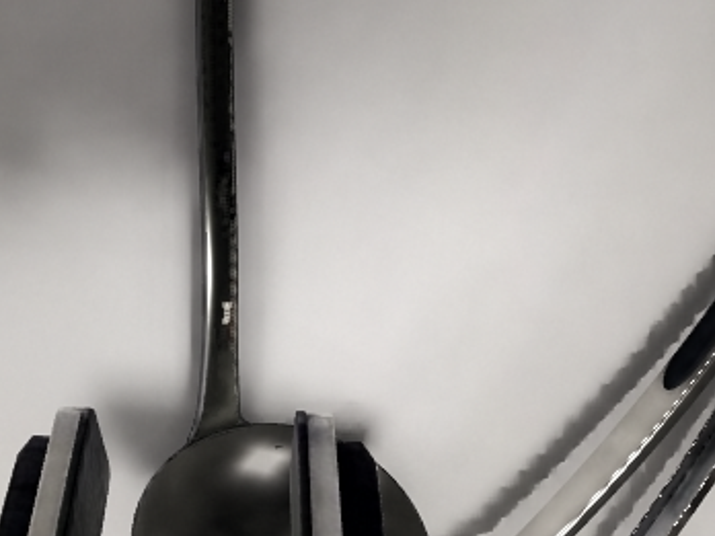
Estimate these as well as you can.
- Compute the depth of pixel (284, 489) in camera coordinates. [centimetres]
- about 22.3 cm
- How much more remote from the camera is pixel (229, 245) than pixel (335, 481)? [centimetres]
- about 7.5 cm
- Could you estimate how far the metal ladle near (206, 532) is from the camera? [centimetres]
- about 20.7 cm
- How far into the scene is pixel (15, 498), counting from the camera? [centimetres]
- about 9.7 cm
